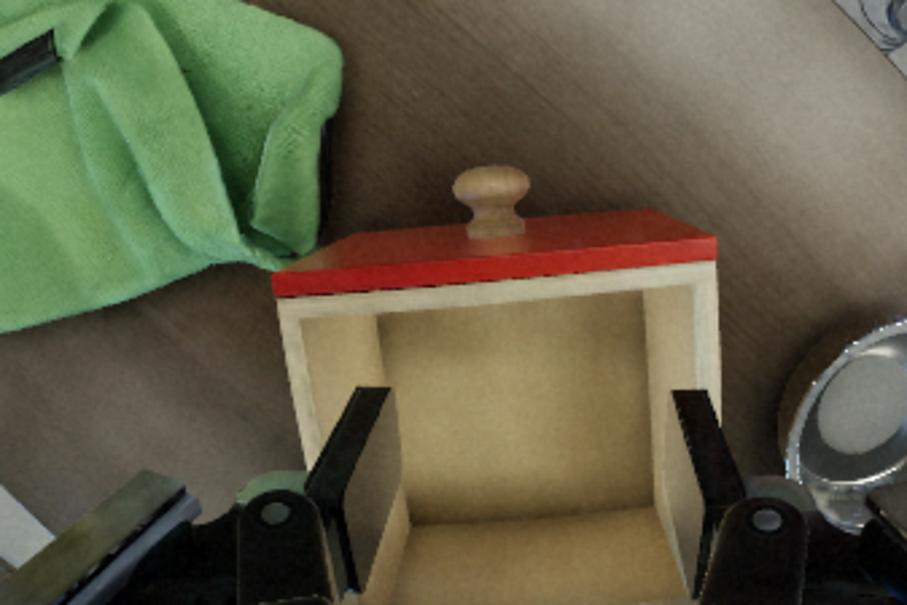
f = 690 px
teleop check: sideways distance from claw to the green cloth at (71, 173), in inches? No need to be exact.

8 in left

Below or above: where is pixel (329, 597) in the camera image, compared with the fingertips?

below

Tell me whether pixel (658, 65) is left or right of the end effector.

right

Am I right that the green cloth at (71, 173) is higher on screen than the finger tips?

yes

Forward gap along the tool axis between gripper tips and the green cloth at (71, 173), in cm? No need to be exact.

roughly 12 cm

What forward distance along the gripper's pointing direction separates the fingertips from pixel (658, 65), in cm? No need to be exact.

roughly 14 cm

